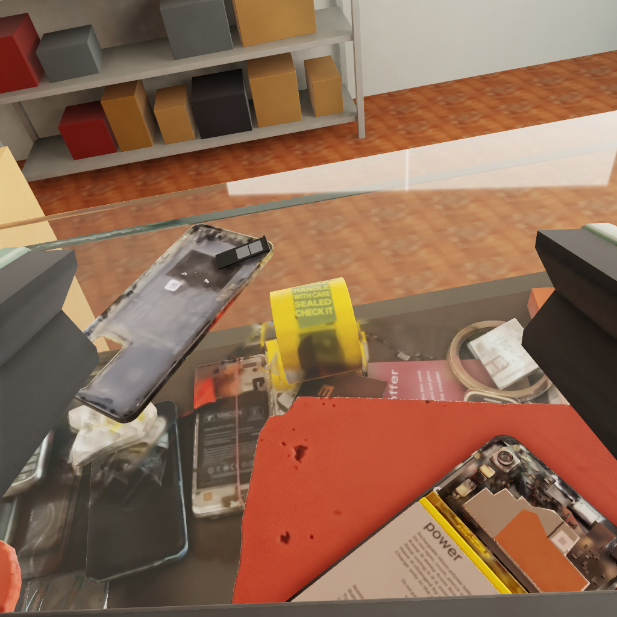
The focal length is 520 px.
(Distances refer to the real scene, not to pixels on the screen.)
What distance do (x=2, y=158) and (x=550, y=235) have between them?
1.121 meters

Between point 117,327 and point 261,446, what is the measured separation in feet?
0.459

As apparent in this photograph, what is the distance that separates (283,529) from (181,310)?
0.546ft

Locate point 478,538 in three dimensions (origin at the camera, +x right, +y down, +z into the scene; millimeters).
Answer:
(73, 98, 223)

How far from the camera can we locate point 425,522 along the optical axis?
0.742 feet

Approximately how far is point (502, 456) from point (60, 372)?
212 millimetres

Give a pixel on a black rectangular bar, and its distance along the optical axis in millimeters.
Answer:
[260,246], 374 millimeters

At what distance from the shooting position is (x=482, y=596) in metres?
0.025

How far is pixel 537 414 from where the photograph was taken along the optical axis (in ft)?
0.860

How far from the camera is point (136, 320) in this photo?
0.347 meters

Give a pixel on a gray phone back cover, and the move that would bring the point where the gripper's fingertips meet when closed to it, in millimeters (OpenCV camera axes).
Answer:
[157,344], offset (-95, 30, 227)

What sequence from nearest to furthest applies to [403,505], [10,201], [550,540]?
1. [550,540]
2. [403,505]
3. [10,201]

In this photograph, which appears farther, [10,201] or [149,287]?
[10,201]

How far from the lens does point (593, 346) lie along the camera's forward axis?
76 mm

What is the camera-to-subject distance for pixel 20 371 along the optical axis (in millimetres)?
75

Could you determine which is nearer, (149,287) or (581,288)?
(581,288)

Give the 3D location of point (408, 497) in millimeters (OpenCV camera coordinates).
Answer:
(46, 88, 241)

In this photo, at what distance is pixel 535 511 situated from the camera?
224 millimetres

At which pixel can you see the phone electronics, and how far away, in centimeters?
(508,499), 22.9 centimeters

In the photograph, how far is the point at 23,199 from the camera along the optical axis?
103.7 cm
